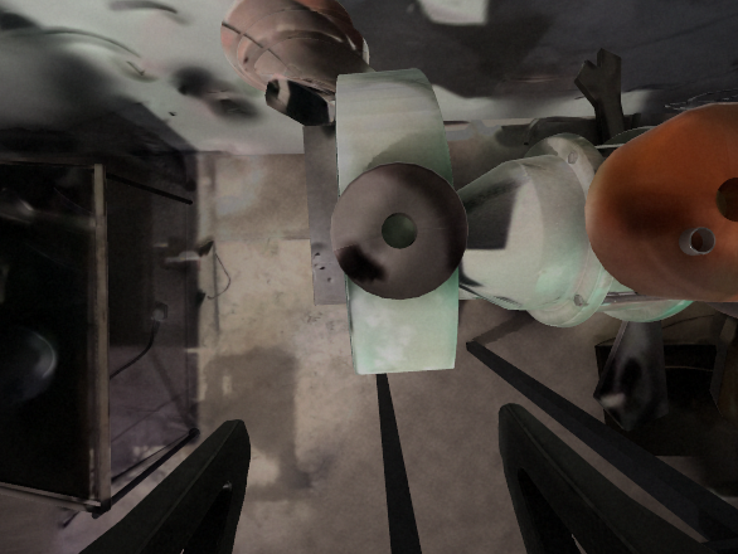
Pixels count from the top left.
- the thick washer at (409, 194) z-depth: 12.7 cm.
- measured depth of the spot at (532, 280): 21.2 cm.
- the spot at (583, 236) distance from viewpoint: 19.9 cm.
